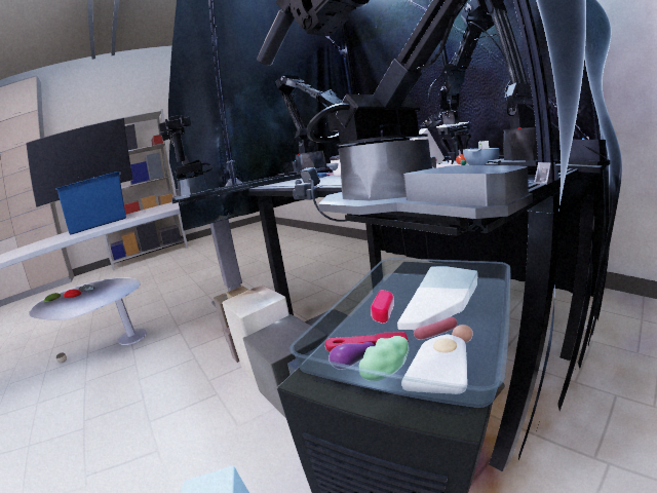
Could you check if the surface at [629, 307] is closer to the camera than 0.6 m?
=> No.
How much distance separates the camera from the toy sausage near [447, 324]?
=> Approximately 0.403 m.
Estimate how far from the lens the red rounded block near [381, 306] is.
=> Approximately 0.465 m.
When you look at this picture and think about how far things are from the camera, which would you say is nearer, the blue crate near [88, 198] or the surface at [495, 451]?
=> The surface at [495, 451].
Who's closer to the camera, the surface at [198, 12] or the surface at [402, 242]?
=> The surface at [198, 12].
